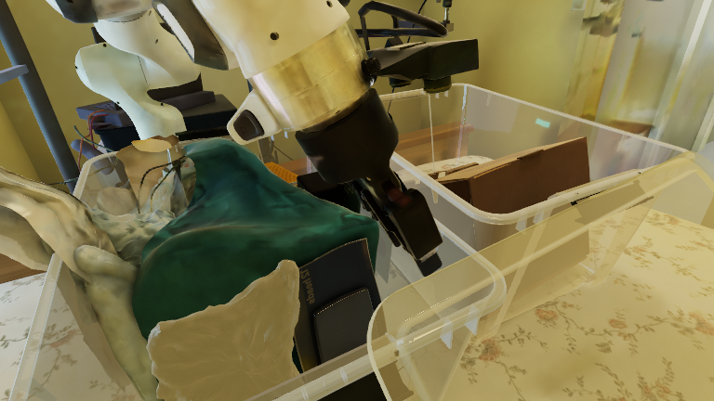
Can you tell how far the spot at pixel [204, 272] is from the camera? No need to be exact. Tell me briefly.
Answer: 0.39 m.
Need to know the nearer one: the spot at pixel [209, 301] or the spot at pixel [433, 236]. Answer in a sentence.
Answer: The spot at pixel [433, 236] is in front.
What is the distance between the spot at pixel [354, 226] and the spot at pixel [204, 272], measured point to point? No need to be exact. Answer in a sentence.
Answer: It's about 0.18 m.
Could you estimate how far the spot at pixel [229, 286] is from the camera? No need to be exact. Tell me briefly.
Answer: 0.40 m from the camera.
